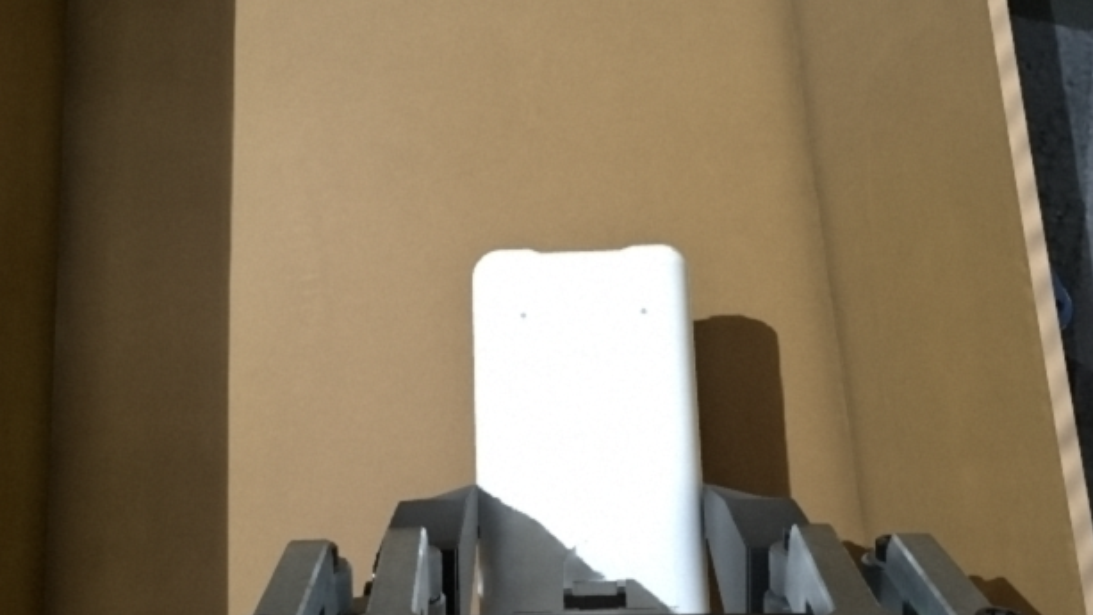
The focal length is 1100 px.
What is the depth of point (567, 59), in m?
0.301
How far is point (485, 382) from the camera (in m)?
0.224
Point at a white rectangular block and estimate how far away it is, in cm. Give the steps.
Pixel: (596, 341)
Opposite edges: (476, 433), (698, 428)
Apparent size = √((698 − 476)² + (433 − 428)²) = 222 px
True size ≈ 4.5 cm
Depth = focal length × true size ÷ apparent size = 1100 × 4.5 ÷ 222 = 22.3 cm
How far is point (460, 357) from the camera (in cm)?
28.5
